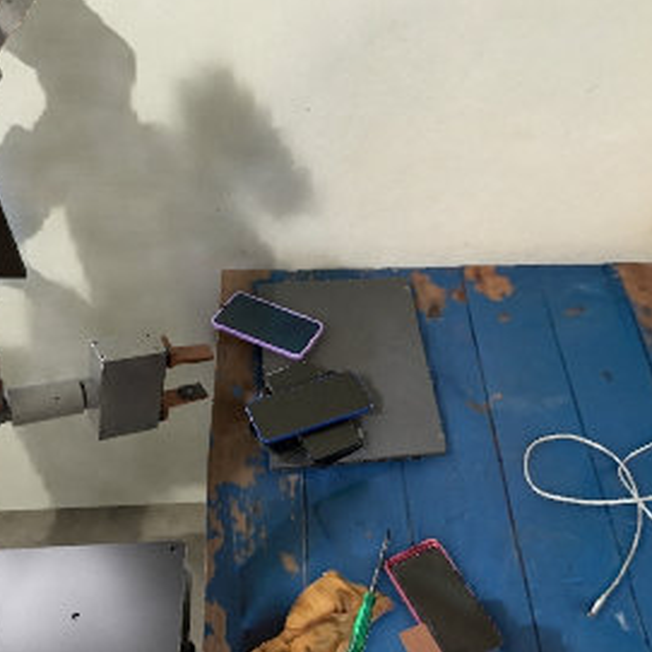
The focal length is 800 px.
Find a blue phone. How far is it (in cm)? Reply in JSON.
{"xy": [350, 390], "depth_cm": 113.3}
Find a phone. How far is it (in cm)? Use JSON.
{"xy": [251, 316], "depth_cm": 124.9}
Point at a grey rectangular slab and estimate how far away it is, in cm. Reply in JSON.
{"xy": [376, 321], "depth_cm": 127.3}
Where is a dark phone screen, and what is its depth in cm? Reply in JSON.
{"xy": [455, 614], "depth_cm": 98.9}
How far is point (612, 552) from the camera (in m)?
1.08
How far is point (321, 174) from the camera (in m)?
1.25
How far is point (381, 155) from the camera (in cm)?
124.2
